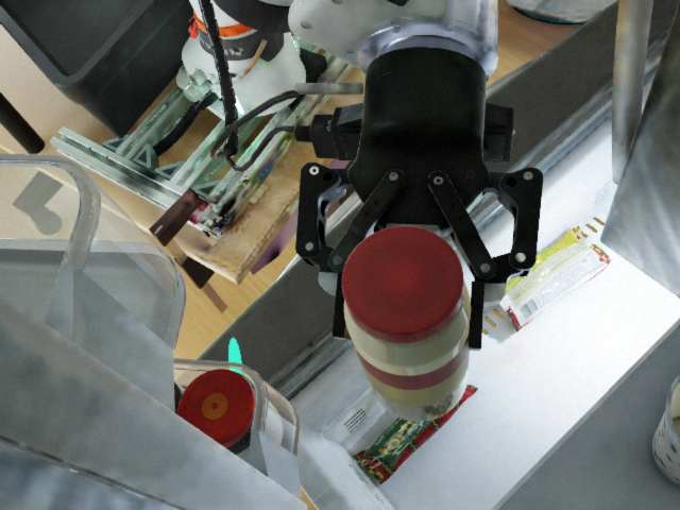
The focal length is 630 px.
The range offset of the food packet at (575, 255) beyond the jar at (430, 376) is 484 millimeters.
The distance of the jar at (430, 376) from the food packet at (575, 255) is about 554 millimeters.
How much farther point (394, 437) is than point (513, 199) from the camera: 409 millimeters.
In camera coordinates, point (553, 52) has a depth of 853 millimeters.
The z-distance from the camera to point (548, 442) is 764 millimeters.
